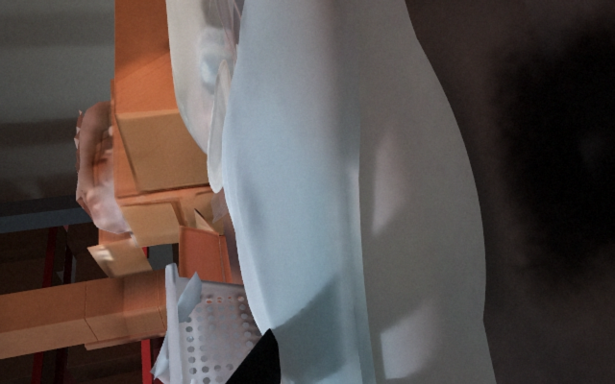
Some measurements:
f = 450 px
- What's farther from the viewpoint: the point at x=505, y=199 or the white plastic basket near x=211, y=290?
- The white plastic basket near x=211, y=290.
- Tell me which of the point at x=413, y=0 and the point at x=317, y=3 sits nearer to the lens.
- The point at x=317, y=3.
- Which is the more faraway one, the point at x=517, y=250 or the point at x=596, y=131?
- The point at x=517, y=250.
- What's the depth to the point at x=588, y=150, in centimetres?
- 8.1cm.
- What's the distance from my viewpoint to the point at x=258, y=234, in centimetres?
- 10.1cm.
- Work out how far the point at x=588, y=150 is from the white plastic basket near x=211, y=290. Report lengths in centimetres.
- 48.8cm.
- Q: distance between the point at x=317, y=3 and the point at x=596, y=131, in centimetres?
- 5.5cm.
